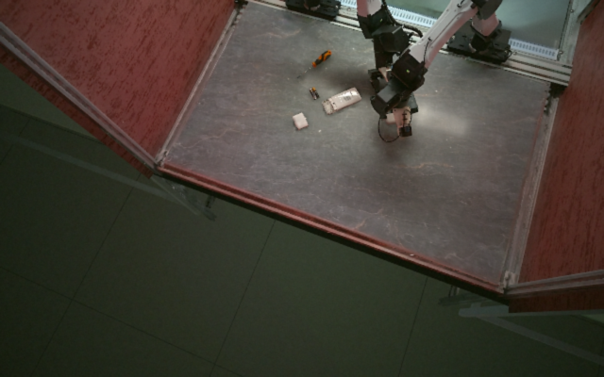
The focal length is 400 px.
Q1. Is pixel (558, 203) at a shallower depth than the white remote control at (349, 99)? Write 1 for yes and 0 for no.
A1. 1

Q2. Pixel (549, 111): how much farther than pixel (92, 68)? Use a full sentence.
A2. Relative to the camera, pixel (549, 111) is deeper than pixel (92, 68) by 0.36 m.

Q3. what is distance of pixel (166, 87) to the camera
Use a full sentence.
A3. Pixel (166, 87) has a depth from the camera of 1.31 m.

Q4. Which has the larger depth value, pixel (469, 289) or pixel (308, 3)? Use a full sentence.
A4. Between pixel (469, 289) and pixel (308, 3), the one lying at greater depth is pixel (308, 3).

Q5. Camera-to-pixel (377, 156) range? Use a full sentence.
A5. The camera sees pixel (377, 156) at a depth of 1.28 m.

